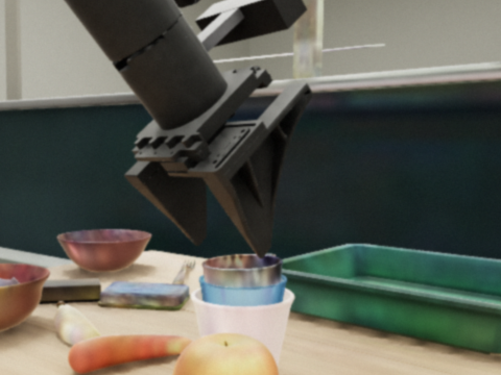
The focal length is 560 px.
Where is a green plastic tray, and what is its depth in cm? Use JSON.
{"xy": [488, 306], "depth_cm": 57.0}
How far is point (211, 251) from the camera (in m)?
1.265
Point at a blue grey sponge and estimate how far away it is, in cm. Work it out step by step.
Position in the image: (134, 298)
Edges: (100, 293), (189, 298)
Size in the image = sqrt((189 - 100)^2 + (298 - 293)^2) = 89 px
True size ≈ 12.0 cm
Distance from the camera = focal length * true size / size in the image = 560 * 12.0 / 89 = 75.5 cm
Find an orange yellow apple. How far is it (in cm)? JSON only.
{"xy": [213, 374], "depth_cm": 38.0}
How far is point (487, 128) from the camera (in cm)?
92.6
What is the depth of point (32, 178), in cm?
161.3
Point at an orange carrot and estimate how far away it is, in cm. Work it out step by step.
Position in the image: (91, 354)
Edges: (67, 359), (182, 336)
Size in the image = sqrt((182 - 67)^2 + (359 - 336)^2) = 117 px
True size ≈ 11.4 cm
Distance from the camera = focal length * true size / size in the image = 560 * 11.4 / 117 = 54.6 cm
